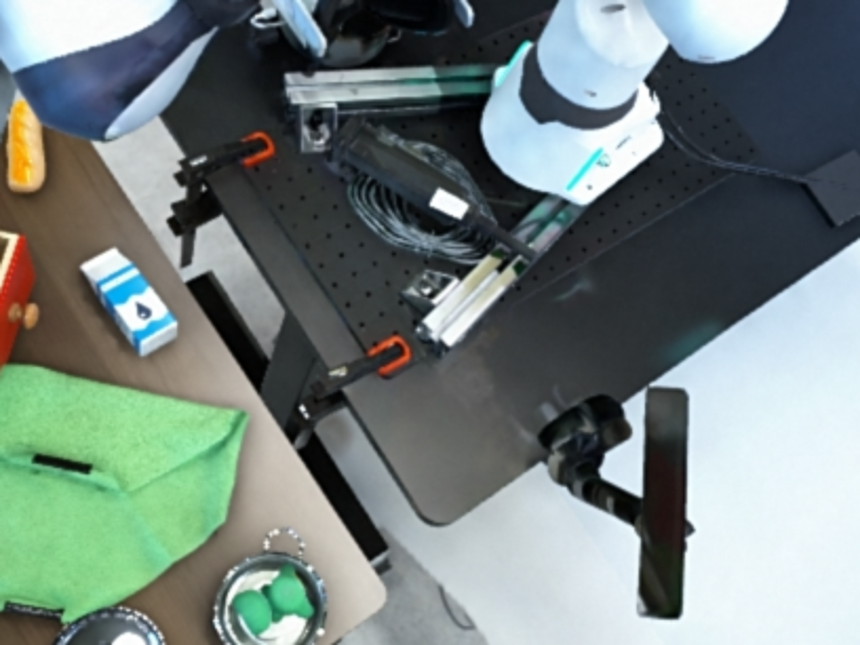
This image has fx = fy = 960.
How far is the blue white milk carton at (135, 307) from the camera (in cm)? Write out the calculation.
Real size ≈ 10.7 cm
Opposite edges: (99, 257), (163, 345)
Size in the image = √((163 - 99)² + (345 - 257)²) = 109 px
Distance from the camera = focal length × real size / size in the image = 960 × 10.7 / 109 = 94.2 cm
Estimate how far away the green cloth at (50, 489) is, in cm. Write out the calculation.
Real size ≈ 21.4 cm
Opposite edges: (24, 615), (75, 377)
Size in the image = √((75 - 24)² + (615 - 377)²) = 243 px
Distance from the camera = focal length × real size / size in the image = 960 × 21.4 / 243 = 84.5 cm
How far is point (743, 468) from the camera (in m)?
1.96
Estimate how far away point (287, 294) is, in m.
0.98
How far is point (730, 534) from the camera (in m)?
1.89
